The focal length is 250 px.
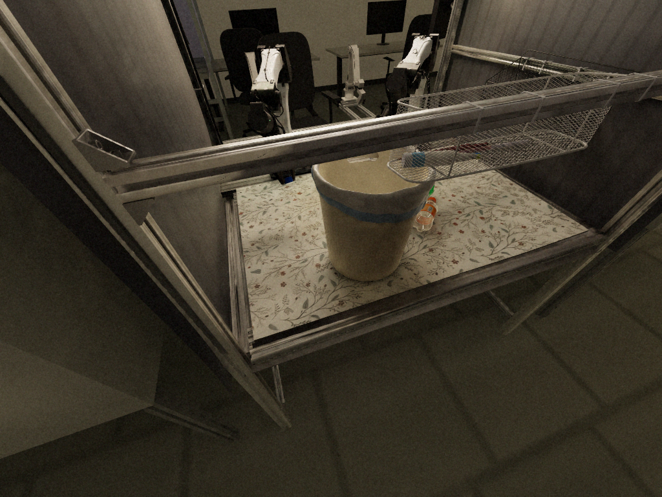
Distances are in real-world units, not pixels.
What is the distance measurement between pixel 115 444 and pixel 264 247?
115.3 centimetres

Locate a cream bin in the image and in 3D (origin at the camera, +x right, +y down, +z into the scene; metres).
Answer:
(369, 241), at (0.089, -0.017, 0.568)

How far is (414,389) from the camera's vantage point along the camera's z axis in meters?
1.181

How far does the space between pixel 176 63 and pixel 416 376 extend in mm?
1587

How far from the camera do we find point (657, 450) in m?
1.001

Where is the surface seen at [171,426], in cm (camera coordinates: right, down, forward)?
(-72.0, 80.5, 111.3)

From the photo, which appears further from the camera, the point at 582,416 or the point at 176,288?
the point at 582,416

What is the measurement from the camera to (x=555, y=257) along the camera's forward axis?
77.6cm

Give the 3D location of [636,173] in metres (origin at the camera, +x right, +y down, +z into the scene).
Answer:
(0.913, -0.225, 0.736)

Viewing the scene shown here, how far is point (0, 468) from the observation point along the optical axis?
103.2cm

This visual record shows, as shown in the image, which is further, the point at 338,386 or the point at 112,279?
the point at 338,386

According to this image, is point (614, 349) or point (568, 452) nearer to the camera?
point (568, 452)

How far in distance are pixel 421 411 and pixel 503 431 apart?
340mm

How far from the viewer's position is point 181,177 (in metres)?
0.262

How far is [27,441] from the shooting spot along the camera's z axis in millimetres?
497

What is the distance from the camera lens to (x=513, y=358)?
126.6 cm

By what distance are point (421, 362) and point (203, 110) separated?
1.575 meters

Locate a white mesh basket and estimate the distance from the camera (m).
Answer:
[575,138], 0.447 m

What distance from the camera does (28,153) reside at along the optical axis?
194 mm
